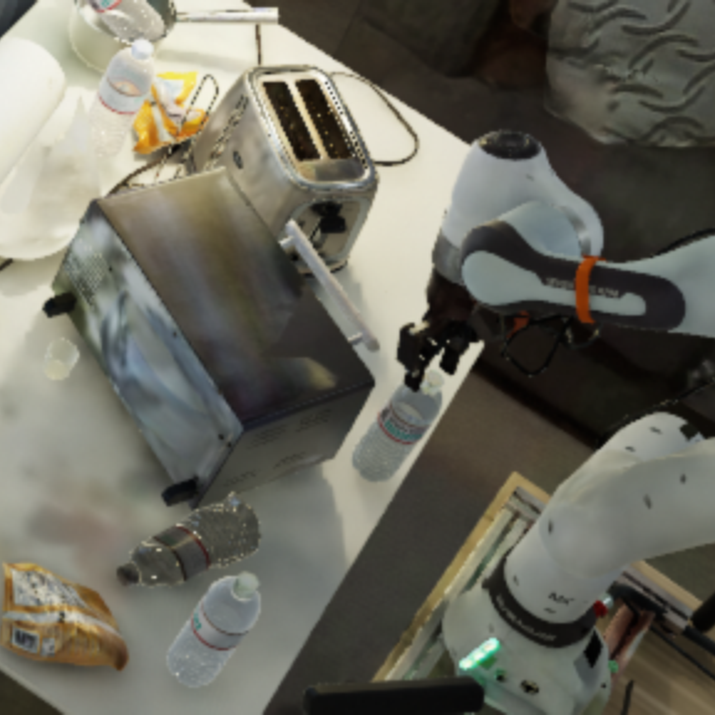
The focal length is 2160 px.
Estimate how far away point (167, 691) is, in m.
2.488
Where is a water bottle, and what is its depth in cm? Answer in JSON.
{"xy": [127, 83], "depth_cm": 283.8}
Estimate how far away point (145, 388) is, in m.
2.580
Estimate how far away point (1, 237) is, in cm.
281.8
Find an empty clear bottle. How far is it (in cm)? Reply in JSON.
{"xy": [199, 530], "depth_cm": 256.7}
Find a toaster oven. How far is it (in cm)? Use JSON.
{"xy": [189, 356], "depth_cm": 253.9}
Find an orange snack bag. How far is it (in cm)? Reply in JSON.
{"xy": [35, 624], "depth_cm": 244.6}
